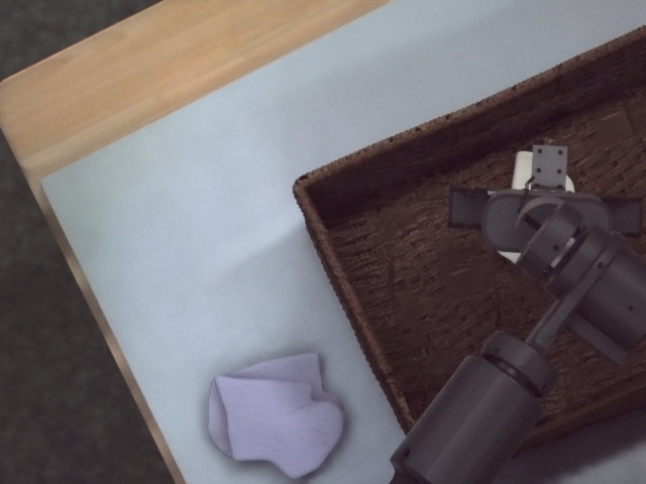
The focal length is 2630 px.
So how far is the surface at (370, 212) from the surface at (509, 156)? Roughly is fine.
roughly 13 centimetres
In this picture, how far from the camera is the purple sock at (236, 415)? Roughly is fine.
roughly 217 centimetres
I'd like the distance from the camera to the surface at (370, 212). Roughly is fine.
roughly 221 centimetres
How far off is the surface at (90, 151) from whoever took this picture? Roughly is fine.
roughly 226 centimetres
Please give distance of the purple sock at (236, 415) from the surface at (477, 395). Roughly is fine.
roughly 43 centimetres
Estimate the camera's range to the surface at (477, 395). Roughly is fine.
roughly 178 centimetres
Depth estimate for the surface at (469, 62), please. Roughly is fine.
roughly 223 centimetres
